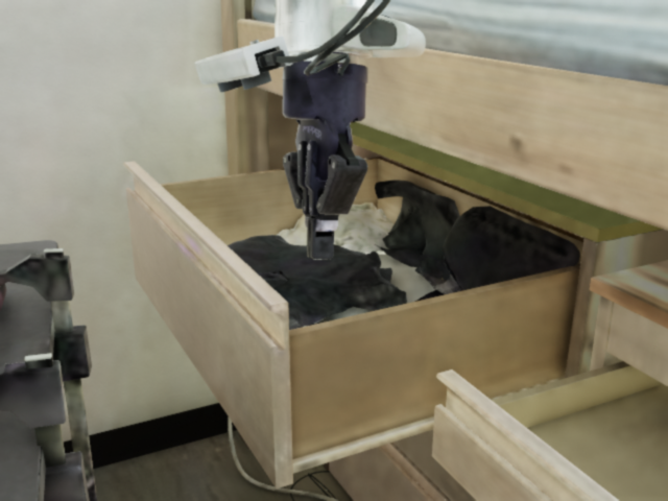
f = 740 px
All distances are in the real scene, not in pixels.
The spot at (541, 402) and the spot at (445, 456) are one hundred eighteen millimetres apart.
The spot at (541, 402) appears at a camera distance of seven hundred eighty-three millimetres.
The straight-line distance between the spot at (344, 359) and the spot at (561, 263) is three hundred four millimetres.
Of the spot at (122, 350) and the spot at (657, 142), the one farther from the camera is the spot at (122, 350).
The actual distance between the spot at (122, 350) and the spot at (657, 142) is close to one thousand two hundred eight millimetres.
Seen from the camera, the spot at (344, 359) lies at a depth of seven hundred thirty-four millimetres.
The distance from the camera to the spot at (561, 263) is eight hundred sixty-nine millimetres.
